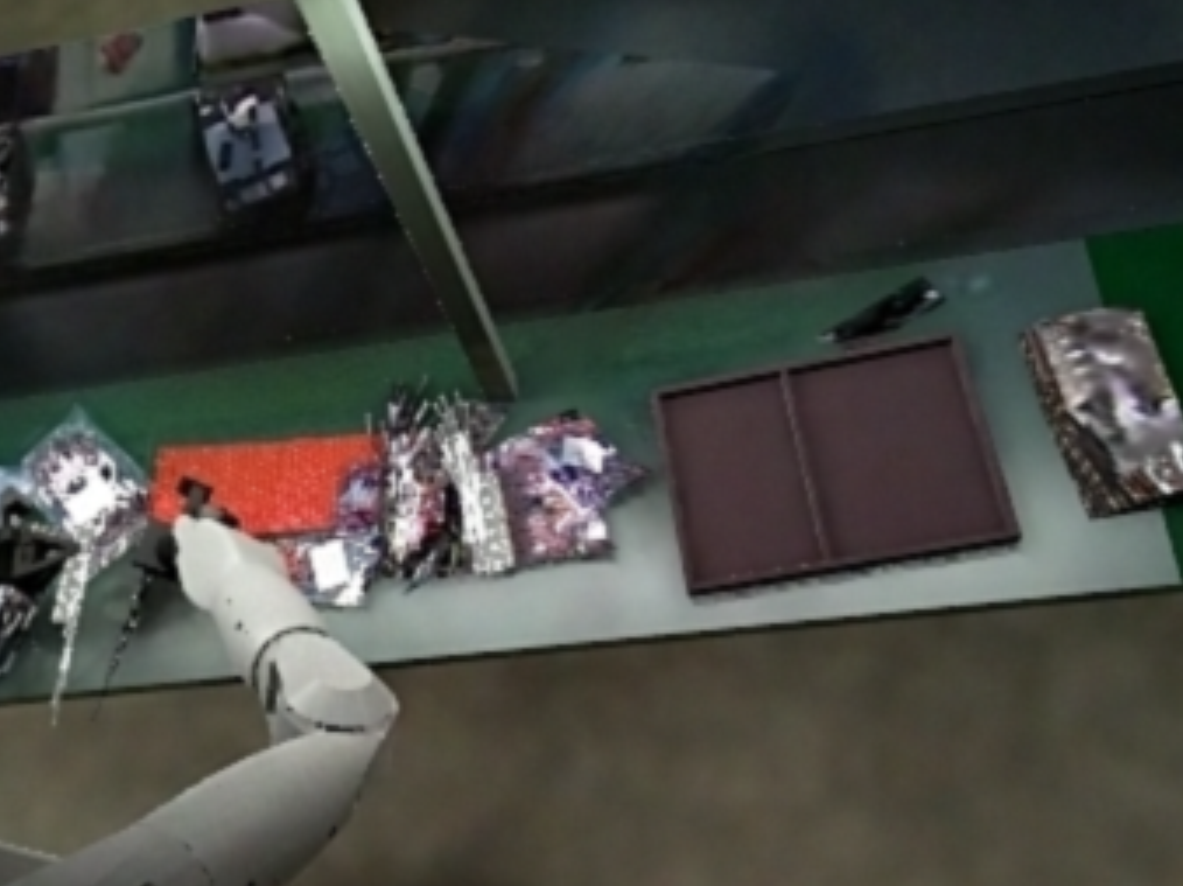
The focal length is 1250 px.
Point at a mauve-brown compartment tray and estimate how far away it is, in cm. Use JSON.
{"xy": [908, 414], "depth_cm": 160.7}
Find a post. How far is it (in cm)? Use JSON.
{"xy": [390, 131], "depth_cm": 122.9}
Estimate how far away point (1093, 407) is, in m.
1.52
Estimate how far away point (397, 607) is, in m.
1.67
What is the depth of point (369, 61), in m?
1.14
